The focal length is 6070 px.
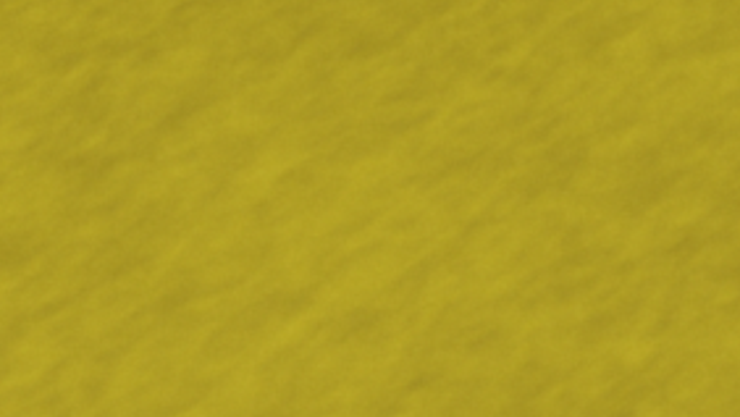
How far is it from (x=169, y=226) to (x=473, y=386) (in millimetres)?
35

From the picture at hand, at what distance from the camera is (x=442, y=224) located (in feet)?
1.810

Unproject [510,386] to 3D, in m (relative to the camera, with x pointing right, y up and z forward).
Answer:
(0.012, -0.016, 0.536)

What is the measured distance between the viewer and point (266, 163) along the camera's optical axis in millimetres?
558

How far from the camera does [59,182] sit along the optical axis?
55.6 centimetres

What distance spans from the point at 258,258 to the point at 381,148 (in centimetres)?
1.9

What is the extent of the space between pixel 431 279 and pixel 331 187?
1.5 centimetres

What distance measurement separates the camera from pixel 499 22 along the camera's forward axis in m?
0.573

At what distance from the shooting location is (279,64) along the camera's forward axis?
569 millimetres

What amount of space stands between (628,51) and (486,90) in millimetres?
14

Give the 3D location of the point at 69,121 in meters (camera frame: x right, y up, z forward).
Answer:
(-0.028, 0.008, 0.563)

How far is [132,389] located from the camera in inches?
21.09

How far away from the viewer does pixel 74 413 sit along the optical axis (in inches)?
21.00

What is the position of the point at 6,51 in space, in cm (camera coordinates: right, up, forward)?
(-3.4, 1.5, 57.0)

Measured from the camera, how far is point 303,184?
1.824ft

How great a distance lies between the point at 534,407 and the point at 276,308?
1.03 inches

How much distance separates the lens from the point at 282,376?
0.537m
